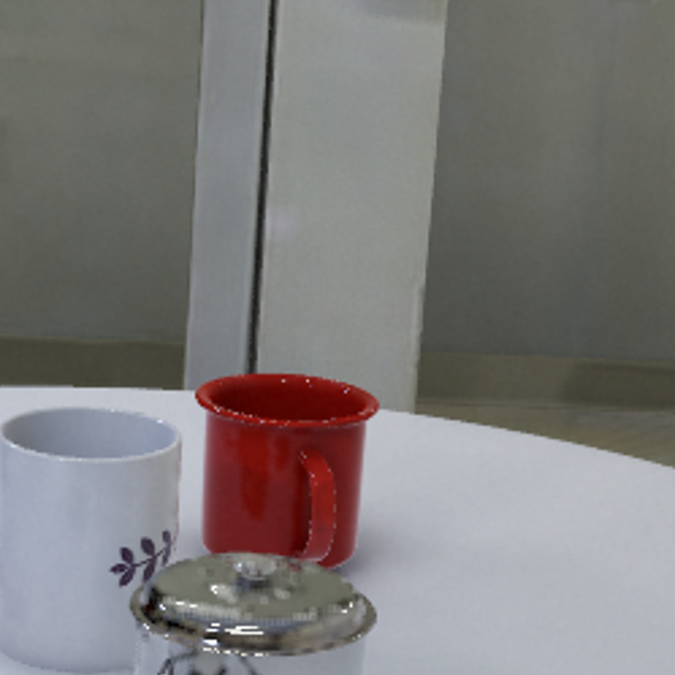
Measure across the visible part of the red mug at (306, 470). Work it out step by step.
Real span ≈ 8.0 cm
Endpoints: (203, 456), (363, 478)
Span in the image = √((363 - 203)² + (478 - 456)²) = 162 px
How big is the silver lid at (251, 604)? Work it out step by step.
Real span ≈ 9.2 cm
Endpoints: (130, 604), (367, 604)
Span in the image = 367 - 130 = 237 px
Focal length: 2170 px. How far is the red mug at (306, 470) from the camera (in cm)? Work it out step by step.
Depth = focal length · real span / span in the image = 2170 · 8.0 / 162 = 107.2 cm
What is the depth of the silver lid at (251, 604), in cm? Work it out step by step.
Depth = focal length · real span / span in the image = 2170 · 9.2 / 237 = 84.2 cm
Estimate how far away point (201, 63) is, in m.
2.15
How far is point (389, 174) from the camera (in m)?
2.19
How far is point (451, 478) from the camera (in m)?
1.24
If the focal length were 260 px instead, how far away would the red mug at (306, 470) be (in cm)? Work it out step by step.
Depth = focal length · real span / span in the image = 260 · 8.0 / 162 = 12.8 cm
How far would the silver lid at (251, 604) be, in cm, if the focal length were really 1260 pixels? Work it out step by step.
Depth = focal length · real span / span in the image = 1260 · 9.2 / 237 = 48.9 cm
